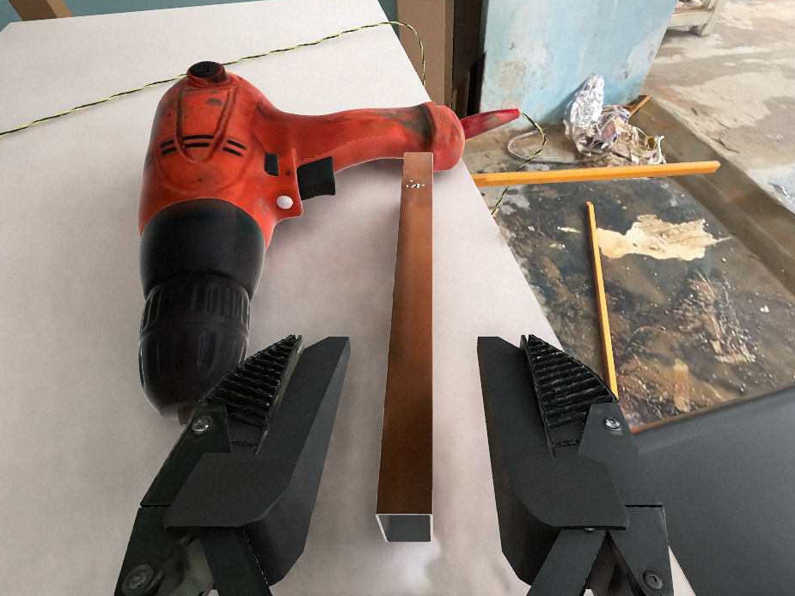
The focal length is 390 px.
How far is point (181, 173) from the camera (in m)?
0.202
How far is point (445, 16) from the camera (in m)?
1.056
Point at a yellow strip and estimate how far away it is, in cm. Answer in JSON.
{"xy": [503, 179], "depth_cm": 35.9}
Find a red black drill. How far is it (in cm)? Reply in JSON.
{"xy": [205, 267], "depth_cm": 17.7}
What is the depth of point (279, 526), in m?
0.098
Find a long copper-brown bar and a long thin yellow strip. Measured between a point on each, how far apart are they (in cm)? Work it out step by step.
Long copper-brown bar: at (404, 478), depth ≈ 13.2 cm
Long thin yellow strip: at (613, 380), depth ≈ 74.7 cm
Difference in the image plane ≈ 38.2 cm
Depth difference = 74.7 - 13.2 = 61.5 cm
Straight-line distance = sqrt(difference in the image plane^2 + depth difference^2) = sqrt(38.2^2 + 61.5^2) = 72.4 cm
